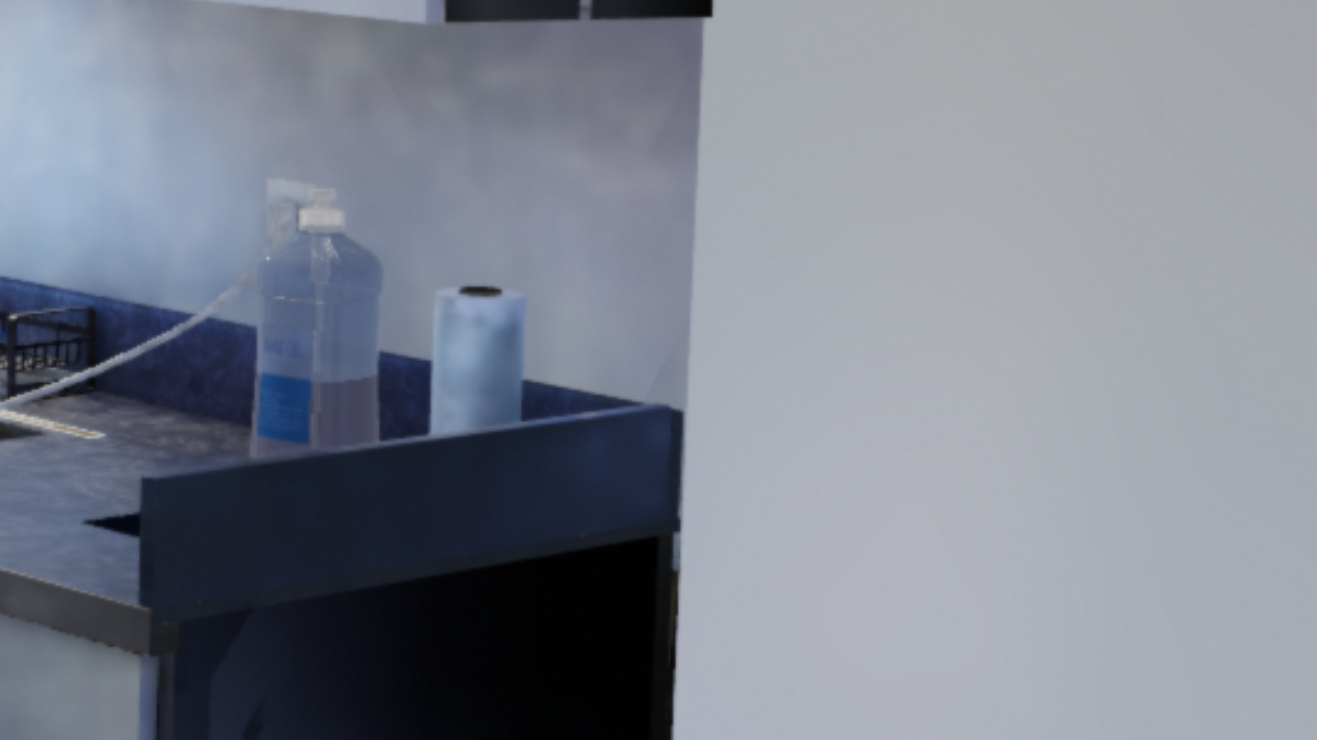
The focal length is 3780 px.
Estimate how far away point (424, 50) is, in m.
3.60
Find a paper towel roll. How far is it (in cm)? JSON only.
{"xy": [481, 329], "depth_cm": 336.0}
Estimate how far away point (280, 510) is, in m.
3.06
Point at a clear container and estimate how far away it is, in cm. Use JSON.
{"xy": [331, 324], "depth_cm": 355.6}
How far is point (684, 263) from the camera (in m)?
3.38
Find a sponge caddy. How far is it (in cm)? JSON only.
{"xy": [30, 363], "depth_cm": 395.9}
